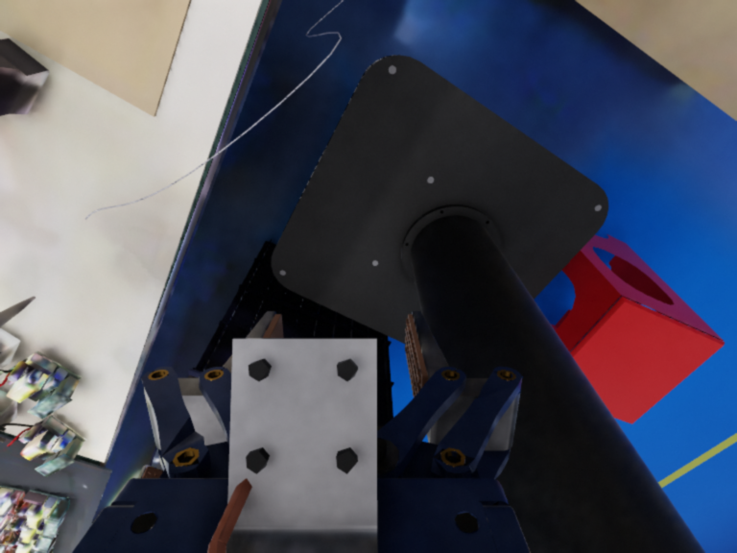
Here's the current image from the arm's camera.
| Euclidean distance to the small electronic component assembly at (49, 384) from fingertips | 391 millimeters. |
| gripper translation to point (23, 387) | Left: 337 millimeters / down: 146 millimeters / forward: 157 millimeters. |
| planar end effector move to point (42, 165) | Left: 256 millimeters / up: 70 millimeters. |
| offset from gripper axis to point (230, 53) | Left: 87 millimeters / up: 149 millimeters. |
